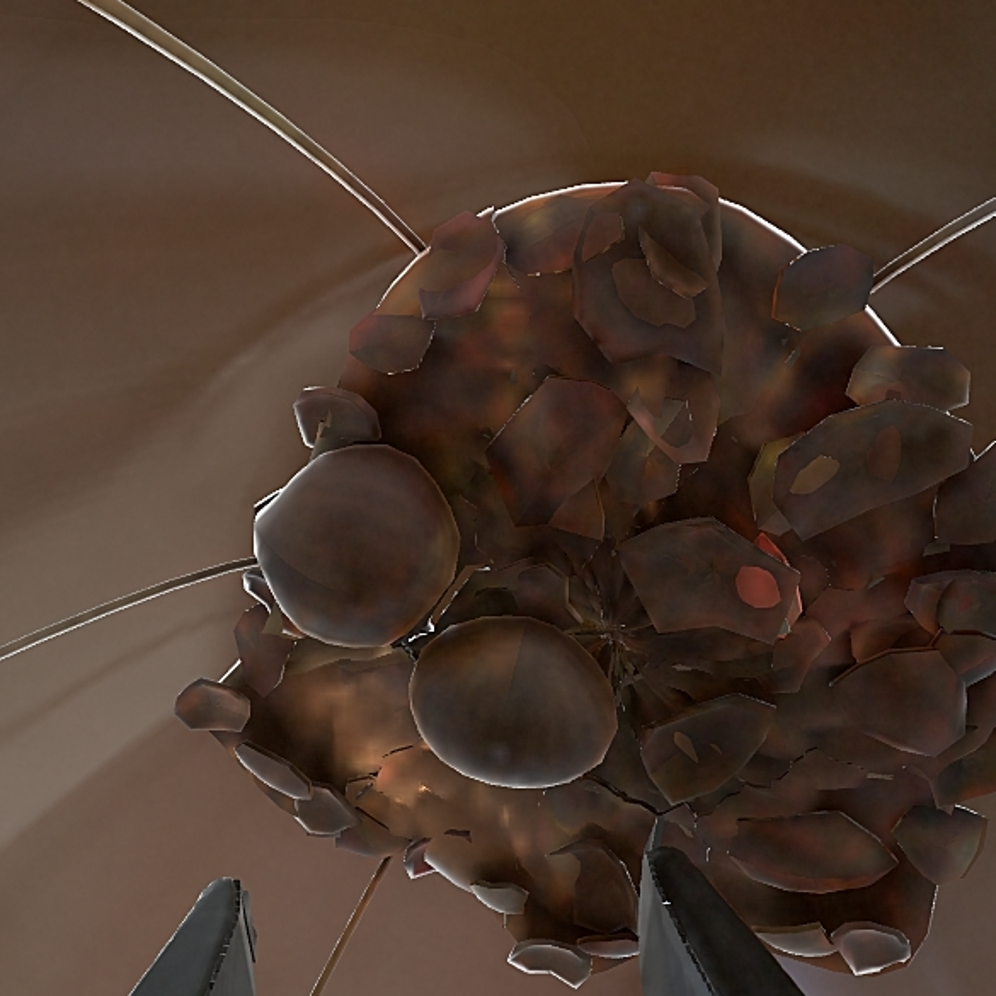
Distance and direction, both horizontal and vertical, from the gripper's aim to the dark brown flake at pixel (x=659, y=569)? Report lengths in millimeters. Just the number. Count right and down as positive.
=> 29, -23
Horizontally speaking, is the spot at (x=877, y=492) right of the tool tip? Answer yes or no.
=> Yes.
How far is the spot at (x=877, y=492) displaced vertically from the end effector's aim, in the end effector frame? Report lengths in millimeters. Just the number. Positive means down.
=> -36
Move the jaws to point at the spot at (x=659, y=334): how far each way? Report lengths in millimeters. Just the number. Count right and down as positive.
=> 26, -54
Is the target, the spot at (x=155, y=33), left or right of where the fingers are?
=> left
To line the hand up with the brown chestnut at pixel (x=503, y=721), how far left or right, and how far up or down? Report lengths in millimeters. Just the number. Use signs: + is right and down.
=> 8, -8
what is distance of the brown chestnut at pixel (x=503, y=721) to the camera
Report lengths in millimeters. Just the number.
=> 112
